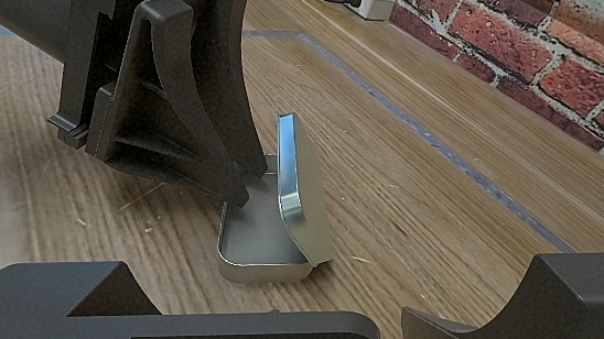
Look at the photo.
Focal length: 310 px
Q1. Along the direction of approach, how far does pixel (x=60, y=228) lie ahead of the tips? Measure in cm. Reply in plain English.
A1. 4.6 cm or so.

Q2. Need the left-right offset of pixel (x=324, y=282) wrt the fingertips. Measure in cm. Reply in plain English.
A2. For pixel (x=324, y=282): 1.1 cm to the left.

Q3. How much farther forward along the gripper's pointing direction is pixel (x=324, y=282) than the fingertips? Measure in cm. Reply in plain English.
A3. Approx. 4.6 cm.

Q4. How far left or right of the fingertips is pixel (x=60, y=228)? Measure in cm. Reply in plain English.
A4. Roughly 16.2 cm to the left.

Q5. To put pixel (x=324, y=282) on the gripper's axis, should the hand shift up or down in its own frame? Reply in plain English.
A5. You'd move down.

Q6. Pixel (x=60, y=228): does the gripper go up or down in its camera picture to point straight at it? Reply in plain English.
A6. Up, in the image.

